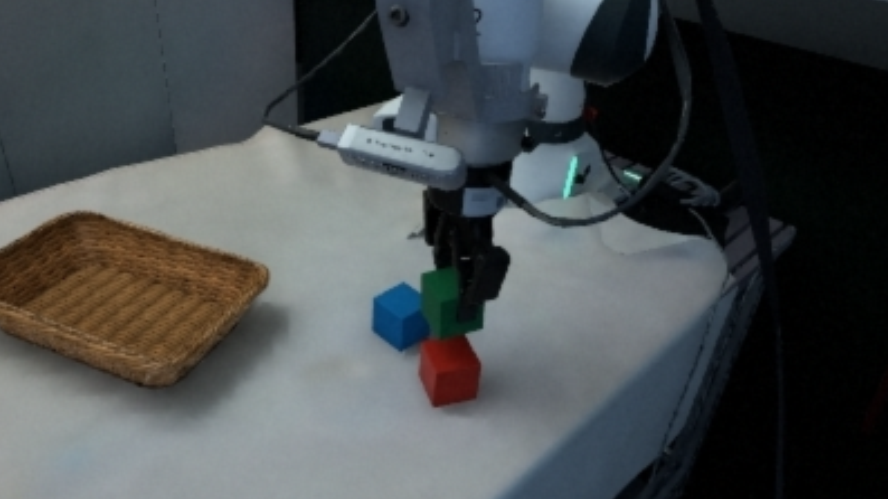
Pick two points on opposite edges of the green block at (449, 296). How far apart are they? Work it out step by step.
Physical size ~ 6.9 cm
Edges: (441, 268), (460, 335)
Size in the image = sqrt((460 - 441)**2 + (335 - 268)**2) = 70 px
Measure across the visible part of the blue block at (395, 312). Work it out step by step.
Physical size ~ 6.7 cm
Edges: (384, 292), (413, 344)
Size in the image = sqrt((413 - 384)**2 + (344 - 292)**2) = 60 px
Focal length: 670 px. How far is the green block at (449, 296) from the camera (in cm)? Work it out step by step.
Depth = focal length * physical size / size in the image = 670 * 6.9 / 70 = 66.0 cm
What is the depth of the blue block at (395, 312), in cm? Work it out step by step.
Depth = focal length * physical size / size in the image = 670 * 6.7 / 60 = 74.8 cm
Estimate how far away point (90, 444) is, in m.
0.626
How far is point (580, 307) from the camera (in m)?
0.858
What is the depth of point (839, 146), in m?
1.024
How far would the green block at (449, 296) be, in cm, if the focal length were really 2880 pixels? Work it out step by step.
Depth = focal length * physical size / size in the image = 2880 * 6.9 / 70 = 283.9 cm
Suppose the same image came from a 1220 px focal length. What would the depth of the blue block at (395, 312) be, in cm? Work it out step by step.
Depth = focal length * physical size / size in the image = 1220 * 6.7 / 60 = 136.2 cm
